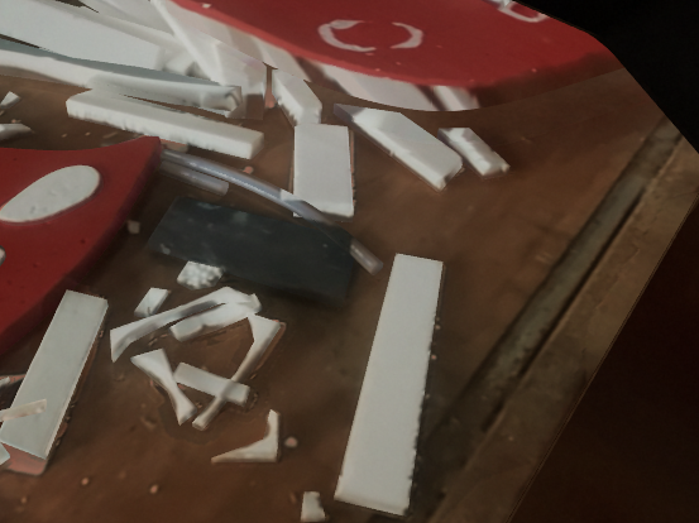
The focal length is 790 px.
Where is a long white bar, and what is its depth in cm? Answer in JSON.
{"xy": [381, 485], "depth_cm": 33.5}
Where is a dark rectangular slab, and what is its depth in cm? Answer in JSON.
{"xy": [283, 258], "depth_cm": 43.1}
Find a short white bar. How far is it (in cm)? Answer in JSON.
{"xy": [66, 337], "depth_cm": 38.7}
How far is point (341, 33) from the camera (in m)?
0.49
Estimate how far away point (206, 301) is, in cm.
40.6
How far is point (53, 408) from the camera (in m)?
0.36
